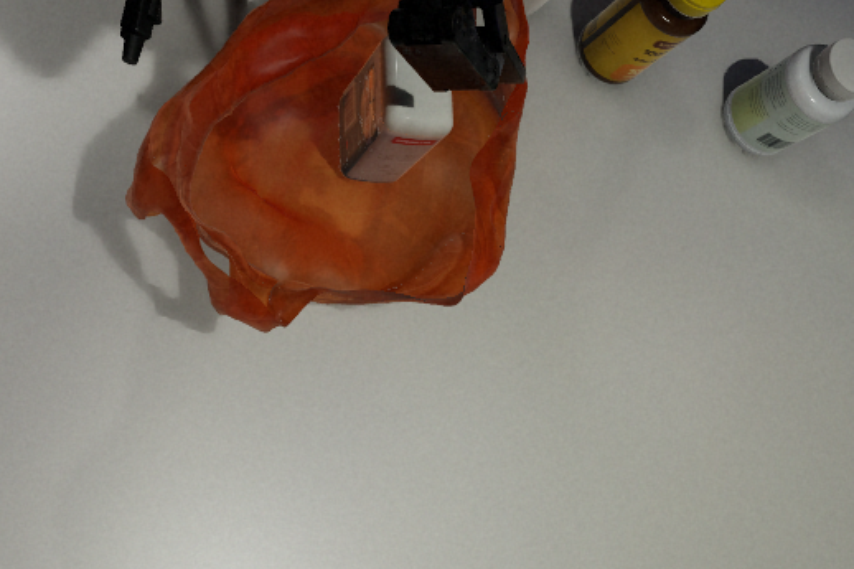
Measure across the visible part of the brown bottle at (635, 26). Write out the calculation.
Real size ≈ 4.8 cm
Endpoints: (614, 1), (660, 57)
Size in pixels = √((660 − 614)² + (57 − 1)²) = 72 px
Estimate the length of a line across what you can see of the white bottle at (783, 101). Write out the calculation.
Real size ≈ 5.3 cm
Endpoints: (768, 69), (802, 138)
Size in pixels = √((802 − 768)² + (138 − 69)²) = 77 px
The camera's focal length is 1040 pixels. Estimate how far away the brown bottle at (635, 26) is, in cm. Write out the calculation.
Distance = focal length × real size / size in pixels = 1040 × 4.8 / 72 = 69.3 cm
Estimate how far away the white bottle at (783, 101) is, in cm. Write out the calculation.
Distance = focal length × real size / size in pixels = 1040 × 5.3 / 77 = 71.6 cm
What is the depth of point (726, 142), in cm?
75.4
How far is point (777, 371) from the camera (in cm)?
72.2
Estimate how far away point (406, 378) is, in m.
0.64
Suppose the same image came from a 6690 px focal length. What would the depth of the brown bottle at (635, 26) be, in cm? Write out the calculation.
Distance = focal length × real size / size in pixels = 6690 × 4.8 / 72 = 446.0 cm
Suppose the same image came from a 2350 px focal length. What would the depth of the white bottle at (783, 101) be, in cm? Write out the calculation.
Distance = focal length × real size / size in pixels = 2350 × 5.3 / 77 = 161.8 cm
